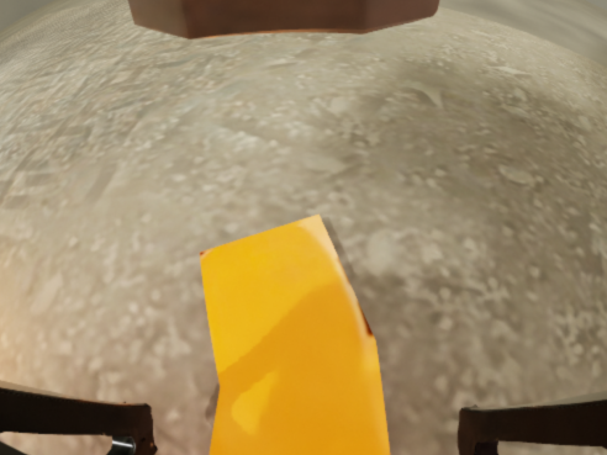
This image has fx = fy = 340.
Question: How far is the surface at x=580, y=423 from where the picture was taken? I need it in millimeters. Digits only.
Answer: 36

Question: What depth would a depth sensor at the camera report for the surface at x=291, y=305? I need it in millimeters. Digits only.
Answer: 126

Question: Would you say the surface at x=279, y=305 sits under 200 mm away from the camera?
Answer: Yes.

